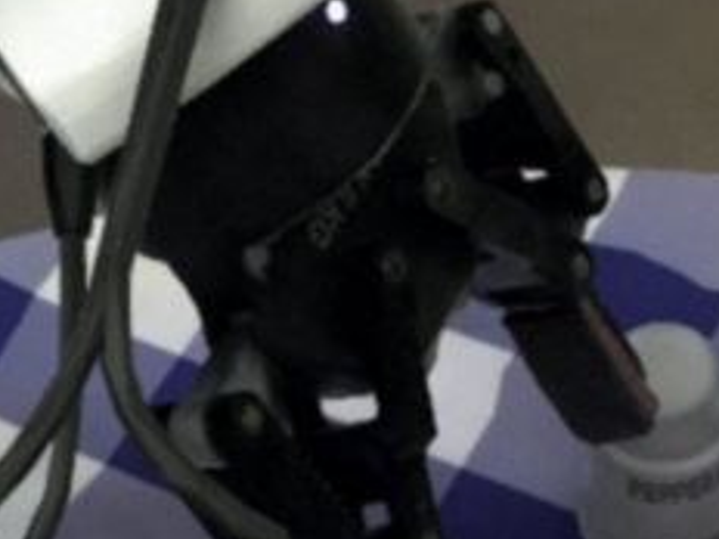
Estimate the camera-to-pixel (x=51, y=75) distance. 62.9cm
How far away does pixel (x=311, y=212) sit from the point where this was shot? 70.6cm
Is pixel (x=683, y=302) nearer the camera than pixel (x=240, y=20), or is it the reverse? pixel (x=240, y=20)
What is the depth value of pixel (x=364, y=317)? 72.7cm
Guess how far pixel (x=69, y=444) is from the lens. 67.8cm
